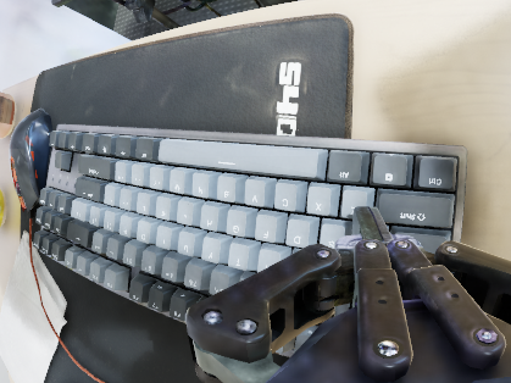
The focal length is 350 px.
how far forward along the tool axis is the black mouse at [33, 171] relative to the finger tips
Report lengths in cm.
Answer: Approx. 12.8 centimeters
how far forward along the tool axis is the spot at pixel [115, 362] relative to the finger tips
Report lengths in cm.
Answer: Approx. 4.5 centimeters
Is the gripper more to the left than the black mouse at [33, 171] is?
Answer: No
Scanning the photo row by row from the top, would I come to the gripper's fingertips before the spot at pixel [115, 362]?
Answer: Yes
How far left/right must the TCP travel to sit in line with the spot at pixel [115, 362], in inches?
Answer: Left: 8.1 inches
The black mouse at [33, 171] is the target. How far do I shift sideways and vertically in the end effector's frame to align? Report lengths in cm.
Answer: Left: 31.7 centimeters, down: 2.1 centimeters
